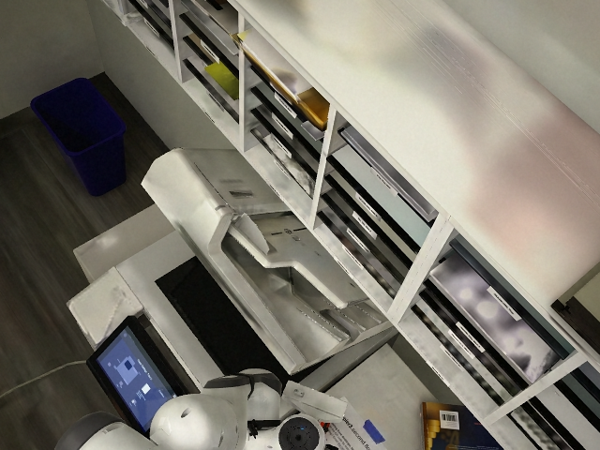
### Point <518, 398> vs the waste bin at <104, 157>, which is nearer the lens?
Point <518, 398>.

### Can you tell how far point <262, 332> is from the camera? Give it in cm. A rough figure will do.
Approx. 128 cm.

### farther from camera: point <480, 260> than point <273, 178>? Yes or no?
No.

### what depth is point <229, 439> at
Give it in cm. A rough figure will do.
Approx. 91 cm.

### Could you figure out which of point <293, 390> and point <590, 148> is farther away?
Point <293, 390>.

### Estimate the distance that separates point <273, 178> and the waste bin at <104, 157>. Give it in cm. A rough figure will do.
Approx. 158 cm.

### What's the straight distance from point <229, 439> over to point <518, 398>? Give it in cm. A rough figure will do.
Approx. 46 cm.

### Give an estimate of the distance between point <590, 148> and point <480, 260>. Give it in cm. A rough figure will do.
Approx. 25 cm.

